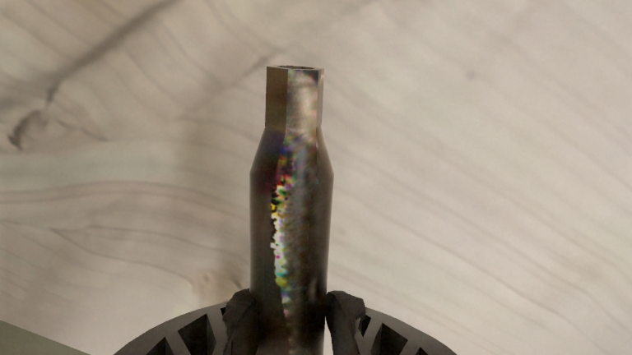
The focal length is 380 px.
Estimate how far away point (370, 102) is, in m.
0.17
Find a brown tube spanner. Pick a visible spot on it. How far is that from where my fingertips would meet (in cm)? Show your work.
Where the fingertips would meet: at (289, 317), depth ≈ 11.5 cm
Brown tube spanner: at (297, 287), depth ≈ 9.2 cm
Forward = object depth - fingertip depth = 9.2 - 11.5 = -2.3 cm
Right of the fingertips ≈ 0.4 cm
Down from the fingertips ≈ -1.5 cm
Distance = sqrt(forward^2 + right^2 + down^2) = sqrt((-2.3)^2 + 0.4^2 + (-1.5)^2) = 2.8 cm
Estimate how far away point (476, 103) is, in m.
0.17
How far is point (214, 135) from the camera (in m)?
0.17
